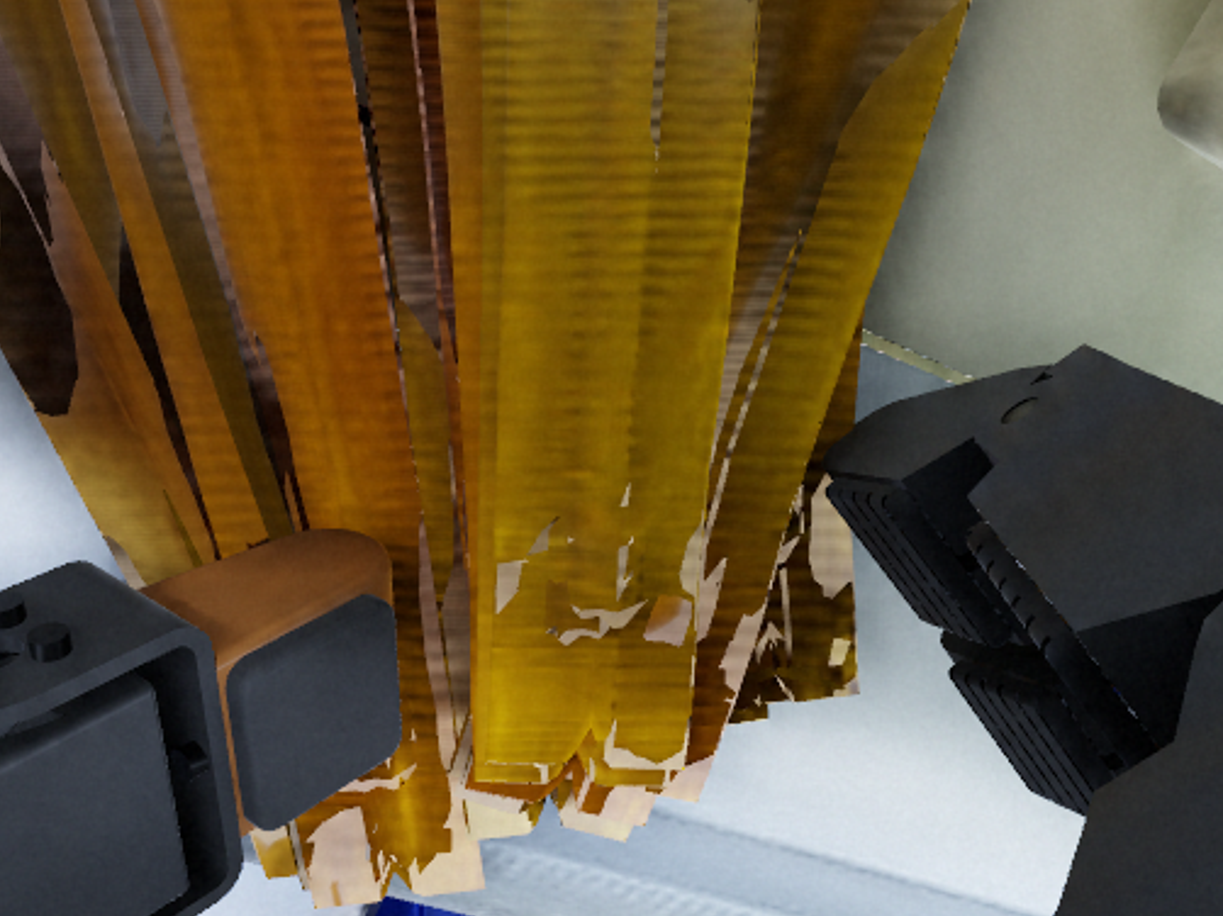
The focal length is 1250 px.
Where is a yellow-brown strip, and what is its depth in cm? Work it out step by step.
Position in the image: (612, 188)
Endpoints: (502, 296), (730, 301)
Apparent size = sqrt((730 - 502)^2 + (301 - 296)^2) = 228 px
True size ≈ 2.4 cm
Depth = focal length * true size / apparent size = 1250 * 2.4 / 228 = 13.2 cm
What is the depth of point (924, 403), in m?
0.140
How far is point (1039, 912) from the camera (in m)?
0.207
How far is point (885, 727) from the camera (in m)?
0.185
